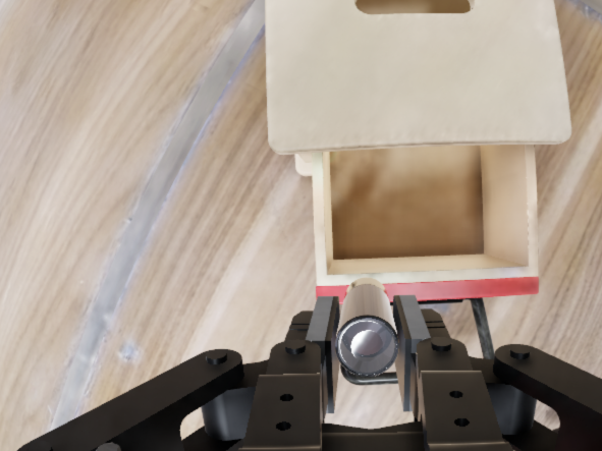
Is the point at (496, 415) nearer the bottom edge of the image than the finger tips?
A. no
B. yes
B
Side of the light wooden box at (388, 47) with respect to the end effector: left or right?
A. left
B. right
B
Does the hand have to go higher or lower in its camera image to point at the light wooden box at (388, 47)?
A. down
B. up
B
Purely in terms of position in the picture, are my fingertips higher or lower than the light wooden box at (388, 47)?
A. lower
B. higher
A
